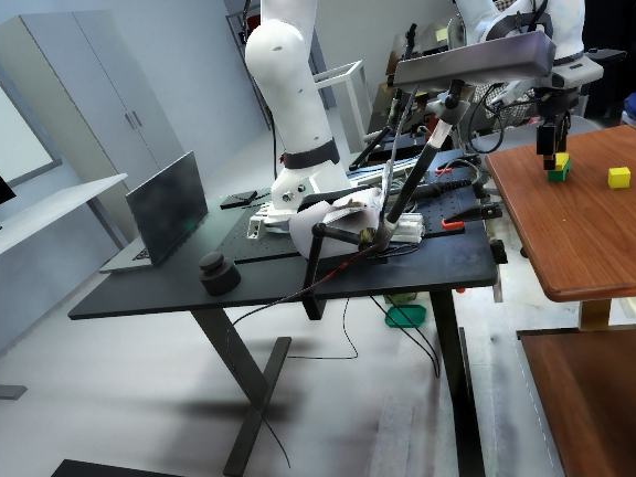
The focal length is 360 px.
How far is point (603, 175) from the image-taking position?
2.490 feet

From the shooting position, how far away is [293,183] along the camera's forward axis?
0.824m

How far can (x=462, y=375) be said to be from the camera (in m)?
1.087

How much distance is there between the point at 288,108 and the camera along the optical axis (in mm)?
724

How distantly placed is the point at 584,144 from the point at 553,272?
52.1 centimetres

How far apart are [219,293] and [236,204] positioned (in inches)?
19.18

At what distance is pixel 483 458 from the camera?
1030 millimetres

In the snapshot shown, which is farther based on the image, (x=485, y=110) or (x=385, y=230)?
(x=485, y=110)

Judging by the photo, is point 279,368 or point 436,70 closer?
point 436,70

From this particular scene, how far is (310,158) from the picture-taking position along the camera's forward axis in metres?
0.782

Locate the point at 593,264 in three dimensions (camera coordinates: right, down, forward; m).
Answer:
(0.434, 0.041, 0.563)

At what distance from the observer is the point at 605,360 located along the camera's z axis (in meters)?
1.129

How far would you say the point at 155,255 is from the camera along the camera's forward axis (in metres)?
0.988

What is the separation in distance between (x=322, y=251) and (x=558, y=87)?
527mm

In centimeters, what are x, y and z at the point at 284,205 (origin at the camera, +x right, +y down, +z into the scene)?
(-8.3, -7.9, 87.4)

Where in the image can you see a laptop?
[171, 210]

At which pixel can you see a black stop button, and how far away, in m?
[216, 271], 0.764 m

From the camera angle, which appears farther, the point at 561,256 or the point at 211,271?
the point at 211,271

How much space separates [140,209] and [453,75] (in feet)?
2.657
